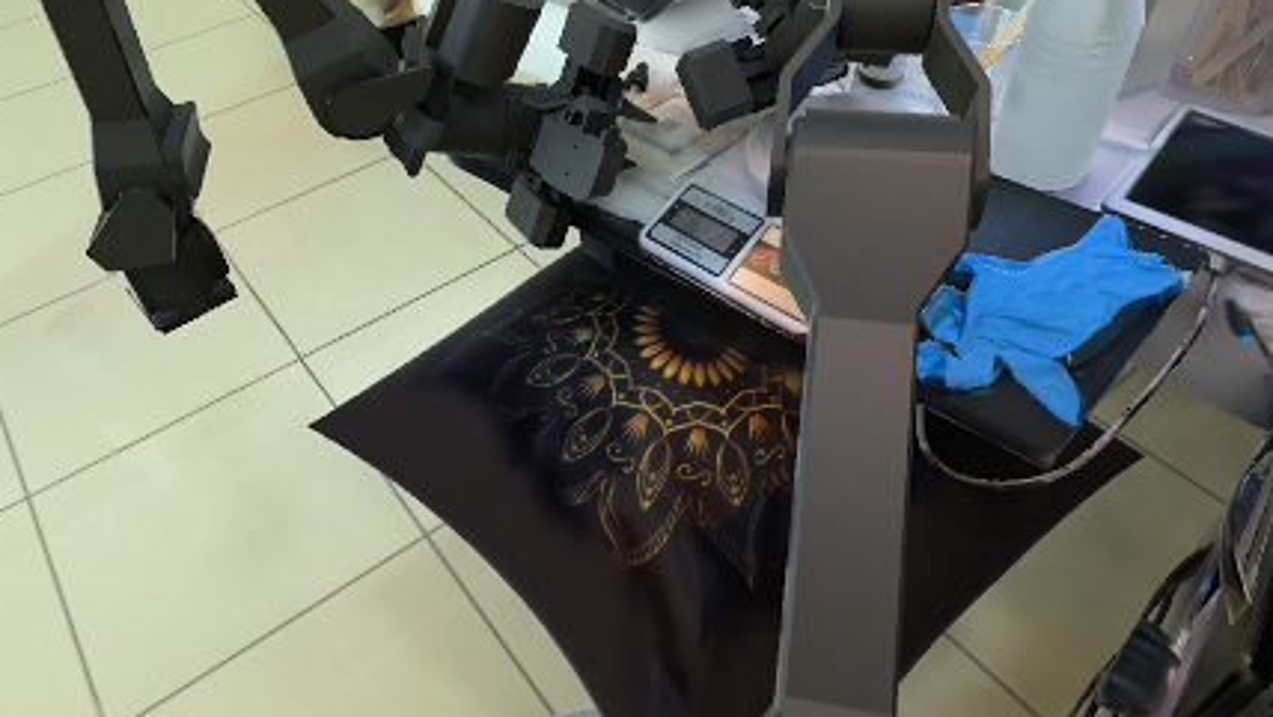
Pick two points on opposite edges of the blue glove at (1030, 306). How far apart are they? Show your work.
Real size ≈ 9.5 cm
Edge pixels: (975, 265), (1092, 353)
Size in the image = √((1092 − 975)² + (353 − 265)²) = 146 px
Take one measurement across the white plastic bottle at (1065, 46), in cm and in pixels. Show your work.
Real size ≈ 8.1 cm
Edge pixels: (1020, 29), (1127, 70)
Size in the image = √((1127 − 1020)² + (70 − 29)²) = 115 px
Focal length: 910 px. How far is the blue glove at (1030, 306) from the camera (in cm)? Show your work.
Depth = focal length × real size / size in the image = 910 × 9.5 / 146 = 59.2 cm
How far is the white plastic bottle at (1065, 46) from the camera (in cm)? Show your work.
Depth = focal length × real size / size in the image = 910 × 8.1 / 115 = 64.1 cm
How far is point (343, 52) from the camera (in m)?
0.567
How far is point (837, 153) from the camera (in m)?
0.347
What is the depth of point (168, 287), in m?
0.668
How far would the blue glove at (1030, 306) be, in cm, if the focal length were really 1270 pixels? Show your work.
Depth = focal length × real size / size in the image = 1270 × 9.5 / 146 = 82.6 cm
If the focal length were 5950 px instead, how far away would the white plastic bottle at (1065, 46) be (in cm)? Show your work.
Depth = focal length × real size / size in the image = 5950 × 8.1 / 115 = 419.1 cm
